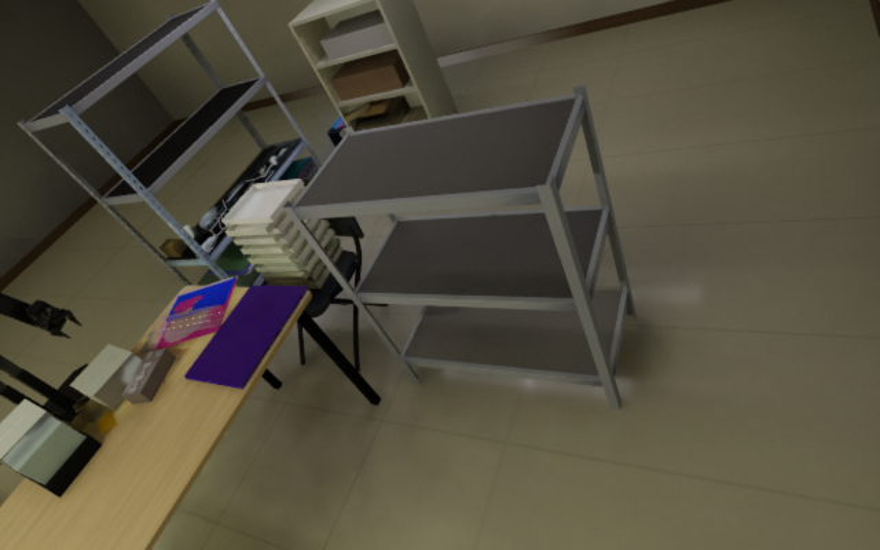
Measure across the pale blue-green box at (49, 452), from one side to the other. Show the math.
Real size ≈ 15.9 cm
Opposite edges: (27, 433), (63, 464)
Size in the image = √((63 - 27)² + (464 - 433)²) = 48 px
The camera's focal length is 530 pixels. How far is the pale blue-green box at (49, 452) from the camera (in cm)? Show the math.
Distance = focal length · real size / size in the image = 530 · 15.9 / 48 = 175.6 cm
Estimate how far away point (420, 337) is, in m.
2.323
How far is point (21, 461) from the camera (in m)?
1.643
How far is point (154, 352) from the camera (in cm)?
196.4
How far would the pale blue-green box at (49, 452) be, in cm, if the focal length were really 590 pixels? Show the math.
Distance = focal length · real size / size in the image = 590 · 15.9 / 48 = 195.4 cm
